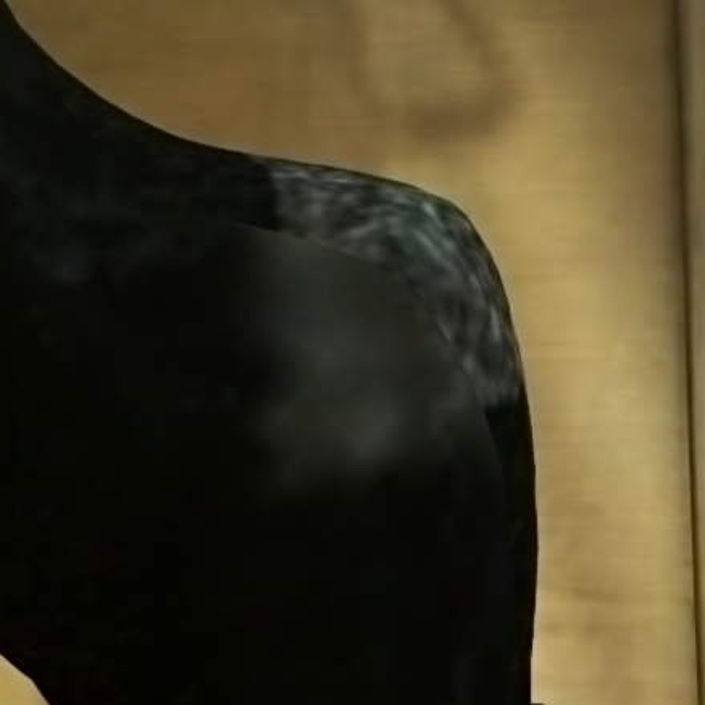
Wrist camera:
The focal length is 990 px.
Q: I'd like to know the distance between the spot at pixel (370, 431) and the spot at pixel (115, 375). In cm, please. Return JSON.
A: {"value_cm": 3.7}
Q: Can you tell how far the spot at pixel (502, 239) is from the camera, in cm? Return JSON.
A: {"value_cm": 27.3}
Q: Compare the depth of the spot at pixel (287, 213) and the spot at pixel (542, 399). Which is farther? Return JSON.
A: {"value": "spot at pixel (542, 399)"}
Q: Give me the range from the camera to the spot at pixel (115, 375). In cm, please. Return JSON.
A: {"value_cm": 12.6}
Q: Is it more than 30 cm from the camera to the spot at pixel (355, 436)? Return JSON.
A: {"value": false}
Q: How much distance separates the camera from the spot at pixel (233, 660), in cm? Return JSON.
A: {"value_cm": 13.4}
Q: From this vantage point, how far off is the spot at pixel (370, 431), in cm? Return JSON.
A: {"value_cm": 14.1}
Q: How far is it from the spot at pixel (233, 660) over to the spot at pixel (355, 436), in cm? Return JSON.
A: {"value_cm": 3.5}
